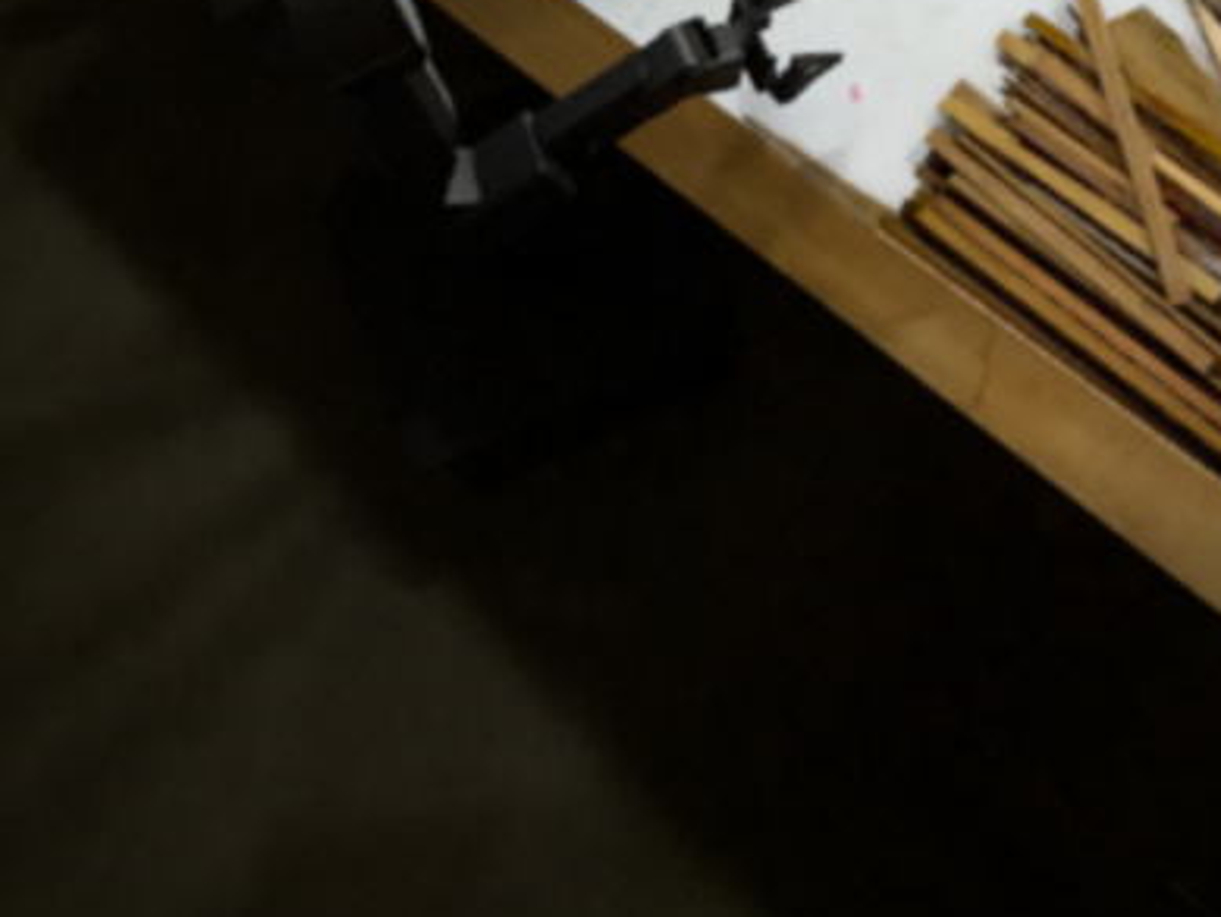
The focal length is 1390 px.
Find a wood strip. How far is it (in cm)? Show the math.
Location: (1002, 186)
Edges: (929, 132), (1209, 367)
Span in the image = √((1209 - 929)² + (367 - 132)²) = 366 px
Real span ≈ 41.3 cm
Depth = focal length × real span / span in the image = 1390 × 41.3 / 366 = 156.8 cm
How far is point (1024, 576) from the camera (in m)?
2.245
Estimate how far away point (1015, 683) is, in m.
2.211
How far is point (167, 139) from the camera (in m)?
3.000
